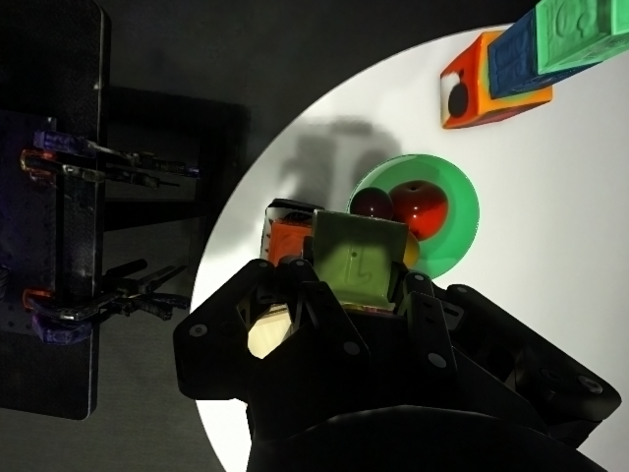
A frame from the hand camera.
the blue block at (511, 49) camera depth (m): 0.25
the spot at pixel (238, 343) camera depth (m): 0.07
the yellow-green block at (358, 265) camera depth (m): 0.15
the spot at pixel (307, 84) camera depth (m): 1.02
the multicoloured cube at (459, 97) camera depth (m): 0.31
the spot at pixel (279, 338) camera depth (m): 0.39
